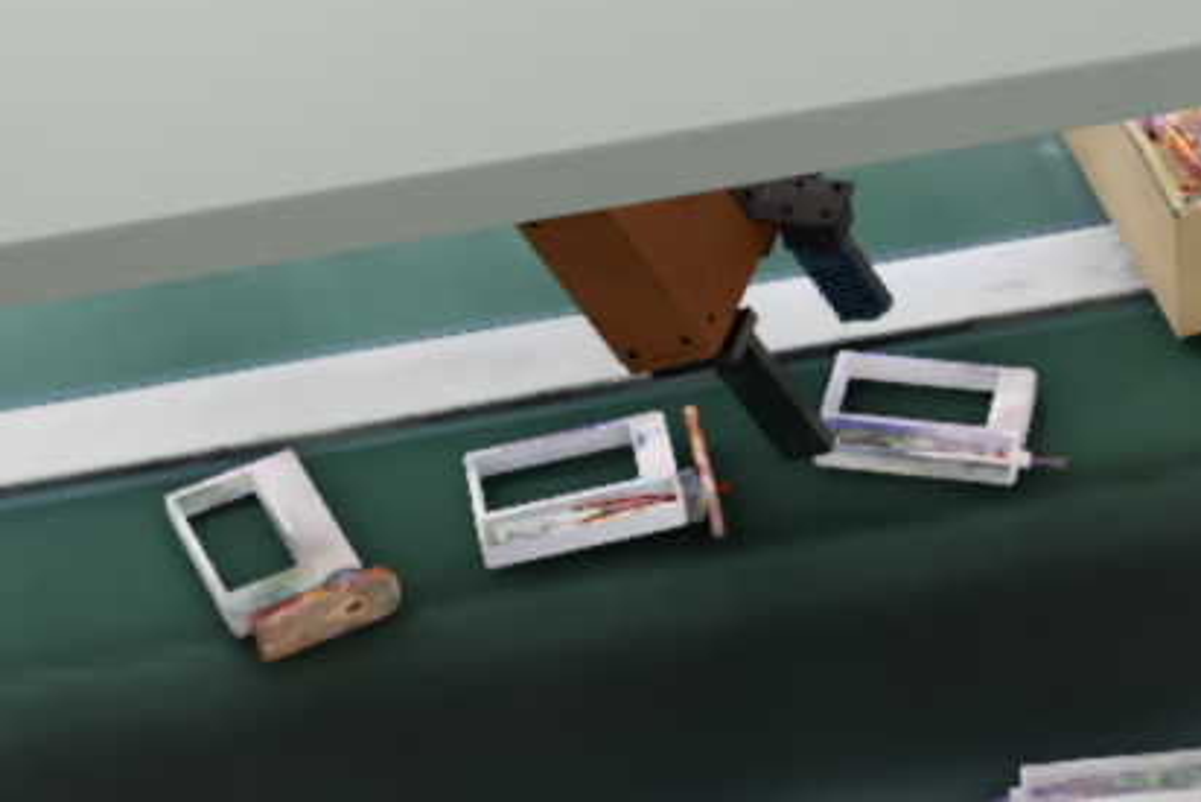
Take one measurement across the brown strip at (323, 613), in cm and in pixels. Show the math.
Actual size ≈ 6.3 cm
Edges: (256, 639), (399, 584)
Size in pixels = √((399 − 256)² + (639 − 584)²) = 153 px
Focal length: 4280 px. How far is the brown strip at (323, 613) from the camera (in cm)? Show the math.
Distance from the camera = focal length × actual size ÷ size in pixels = 4280 × 6.3 ÷ 153 = 176.2 cm
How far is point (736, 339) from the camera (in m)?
1.691
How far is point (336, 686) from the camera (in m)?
1.739
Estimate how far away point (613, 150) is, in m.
1.233
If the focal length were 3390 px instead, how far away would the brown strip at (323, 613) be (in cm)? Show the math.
Distance from the camera = focal length × actual size ÷ size in pixels = 3390 × 6.3 ÷ 153 = 139.6 cm
